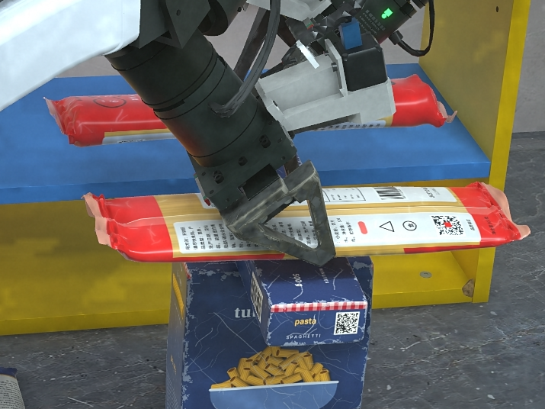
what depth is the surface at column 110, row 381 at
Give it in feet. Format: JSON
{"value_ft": 5.3}
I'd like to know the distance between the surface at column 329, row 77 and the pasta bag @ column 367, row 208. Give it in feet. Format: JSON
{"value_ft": 0.4}
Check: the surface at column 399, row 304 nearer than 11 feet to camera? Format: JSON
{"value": true}
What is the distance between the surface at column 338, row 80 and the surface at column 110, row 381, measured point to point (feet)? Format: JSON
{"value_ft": 1.4}
